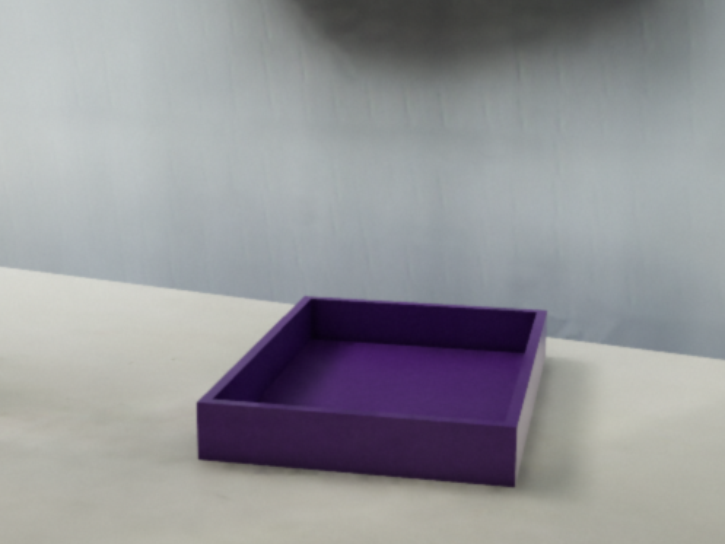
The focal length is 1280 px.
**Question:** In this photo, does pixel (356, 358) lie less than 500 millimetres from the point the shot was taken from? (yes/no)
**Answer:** No

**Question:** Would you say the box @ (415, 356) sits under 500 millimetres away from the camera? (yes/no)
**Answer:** No

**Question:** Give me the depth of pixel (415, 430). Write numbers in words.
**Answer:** Seven hundred eighty-two millimetres

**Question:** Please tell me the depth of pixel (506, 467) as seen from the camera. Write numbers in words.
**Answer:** Seven hundred seventy-five millimetres

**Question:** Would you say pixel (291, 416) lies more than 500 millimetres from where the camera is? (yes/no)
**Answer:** Yes

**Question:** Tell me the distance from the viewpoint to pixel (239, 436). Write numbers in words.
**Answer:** Eight hundred seven millimetres

